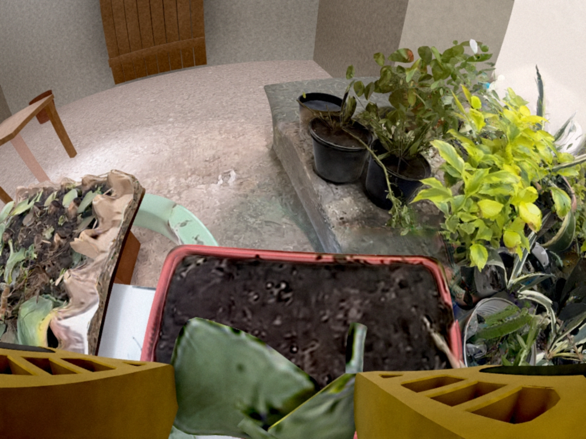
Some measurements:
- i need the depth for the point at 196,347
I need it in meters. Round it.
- approx. 0.07 meters
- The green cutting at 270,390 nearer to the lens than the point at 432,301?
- yep
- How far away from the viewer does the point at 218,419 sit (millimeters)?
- approx. 60 millimeters
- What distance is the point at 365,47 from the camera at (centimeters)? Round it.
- approx. 147 centimeters
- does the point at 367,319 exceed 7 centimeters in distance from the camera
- yep
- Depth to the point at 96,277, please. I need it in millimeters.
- approx. 202 millimeters
